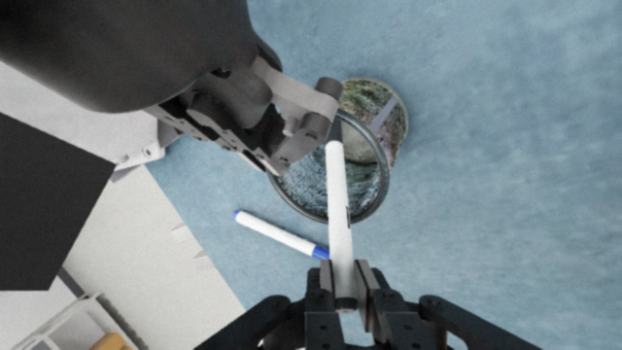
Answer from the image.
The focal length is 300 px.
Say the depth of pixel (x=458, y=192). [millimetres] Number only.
270
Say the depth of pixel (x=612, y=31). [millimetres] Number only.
184
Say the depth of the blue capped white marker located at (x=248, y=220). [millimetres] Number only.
389
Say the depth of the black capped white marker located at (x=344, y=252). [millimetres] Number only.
175
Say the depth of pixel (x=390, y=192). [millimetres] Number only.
299
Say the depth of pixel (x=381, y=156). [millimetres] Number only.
174
